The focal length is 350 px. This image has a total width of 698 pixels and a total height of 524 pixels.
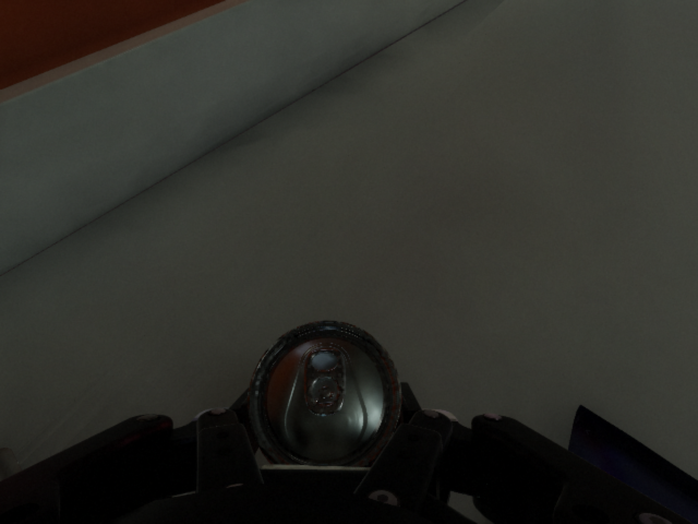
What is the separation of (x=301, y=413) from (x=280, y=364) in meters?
0.020

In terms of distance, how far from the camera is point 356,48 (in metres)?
0.410

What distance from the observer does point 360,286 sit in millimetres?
264

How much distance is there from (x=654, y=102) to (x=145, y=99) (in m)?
0.505

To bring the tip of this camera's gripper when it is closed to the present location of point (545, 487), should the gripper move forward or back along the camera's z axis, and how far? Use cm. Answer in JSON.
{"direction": "back", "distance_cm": 8.1}

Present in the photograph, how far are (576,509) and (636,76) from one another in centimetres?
52.3

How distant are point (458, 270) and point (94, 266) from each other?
28.0 centimetres

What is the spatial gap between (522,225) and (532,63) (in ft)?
0.849

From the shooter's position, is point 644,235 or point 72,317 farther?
point 644,235

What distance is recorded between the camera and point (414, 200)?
1.017 feet

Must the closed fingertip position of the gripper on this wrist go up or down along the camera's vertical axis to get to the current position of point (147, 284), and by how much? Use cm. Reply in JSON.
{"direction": "up", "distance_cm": 4.7}

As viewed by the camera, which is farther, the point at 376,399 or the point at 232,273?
the point at 232,273

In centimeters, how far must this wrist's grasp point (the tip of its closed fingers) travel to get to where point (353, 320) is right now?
9.0

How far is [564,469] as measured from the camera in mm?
80

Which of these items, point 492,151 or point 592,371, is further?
point 492,151

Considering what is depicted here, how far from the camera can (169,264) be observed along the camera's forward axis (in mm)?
274

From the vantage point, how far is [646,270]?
0.892 feet

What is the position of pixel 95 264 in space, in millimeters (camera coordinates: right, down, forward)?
(-196, 2, 274)

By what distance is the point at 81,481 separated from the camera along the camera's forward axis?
0.272 feet

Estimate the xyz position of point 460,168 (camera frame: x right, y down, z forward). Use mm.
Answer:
(104, -87, 331)

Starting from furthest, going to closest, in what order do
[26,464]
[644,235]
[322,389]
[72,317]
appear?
[644,235] → [72,317] → [26,464] → [322,389]

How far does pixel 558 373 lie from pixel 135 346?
280 millimetres

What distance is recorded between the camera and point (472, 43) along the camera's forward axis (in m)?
0.454

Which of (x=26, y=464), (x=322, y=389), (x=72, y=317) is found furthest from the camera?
(x=72, y=317)

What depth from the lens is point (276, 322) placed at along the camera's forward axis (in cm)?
24.9

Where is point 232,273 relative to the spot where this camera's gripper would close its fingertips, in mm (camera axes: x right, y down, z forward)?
(-80, -55, 107)

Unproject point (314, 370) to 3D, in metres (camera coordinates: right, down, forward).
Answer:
(-0.012, 0.039, 0.127)
